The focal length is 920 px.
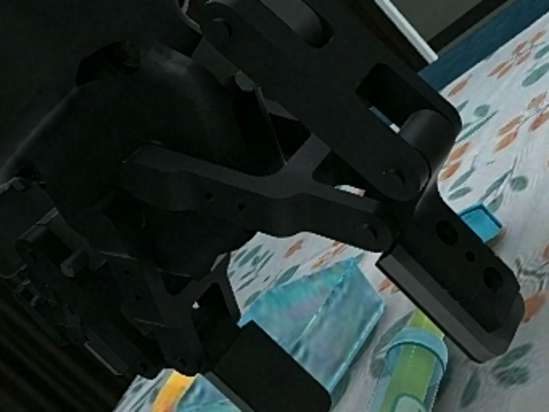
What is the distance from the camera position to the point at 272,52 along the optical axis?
0.190 m

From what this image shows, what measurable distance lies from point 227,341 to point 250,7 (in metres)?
0.126

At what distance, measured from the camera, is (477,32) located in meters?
1.053

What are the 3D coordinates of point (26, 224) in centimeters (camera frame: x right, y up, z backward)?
(-17.1, -1.3, -67.4)

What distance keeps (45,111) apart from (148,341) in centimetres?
10.2

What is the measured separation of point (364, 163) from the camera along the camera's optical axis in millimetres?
195

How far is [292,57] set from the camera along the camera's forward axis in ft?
0.620

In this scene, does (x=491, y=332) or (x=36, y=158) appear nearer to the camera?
(x=491, y=332)

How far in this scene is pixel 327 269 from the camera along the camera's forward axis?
631 mm

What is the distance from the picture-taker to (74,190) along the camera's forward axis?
25.8 centimetres

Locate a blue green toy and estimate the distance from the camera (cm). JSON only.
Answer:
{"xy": [408, 358], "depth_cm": 45.6}

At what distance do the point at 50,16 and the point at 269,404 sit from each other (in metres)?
0.134

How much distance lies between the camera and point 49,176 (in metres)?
0.260

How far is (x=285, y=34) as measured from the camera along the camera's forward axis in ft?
0.628

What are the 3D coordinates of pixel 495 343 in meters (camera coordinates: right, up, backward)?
(0.052, -0.033, -0.214)

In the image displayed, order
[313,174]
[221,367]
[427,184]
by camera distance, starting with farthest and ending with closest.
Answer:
[221,367], [313,174], [427,184]

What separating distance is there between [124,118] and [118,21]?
0.084ft

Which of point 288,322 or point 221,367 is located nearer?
point 221,367
